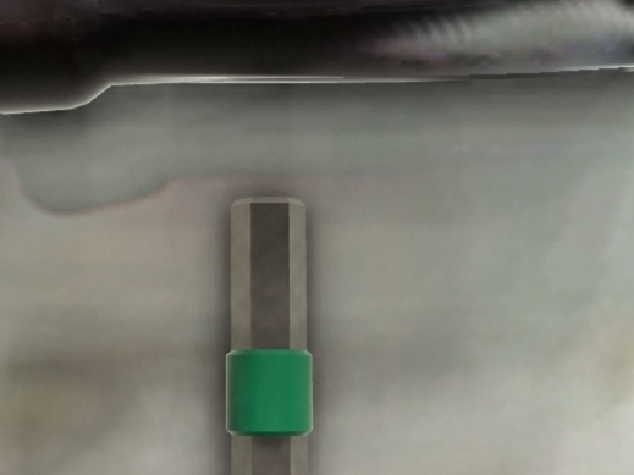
- Need depth of the surface at [563, 386] from the camera. I need it in cm.
- 17.0 cm
- distance from camera to the surface at [511, 421] (cm)?
- 16.9 cm
- I need the actual distance from the surface at [197, 183] to the surface at [563, 386], not the on-screen one. I need it in cm.
- 5.2 cm
- Next, the distance between the surface at [137, 249] and the surface at [67, 386]. I need it in cm.
- 1.9 cm
- How far off is the surface at [67, 386] from whoever took this picture (cm)?
- 16.5 cm
- Give the depth of the surface at [197, 183] relative to the camera. I need it in cm.
- 16.9 cm
- Give the 3D distance separating the surface at [630, 134] and the surface at [54, 326]. I need it in cm.
- 7.7 cm
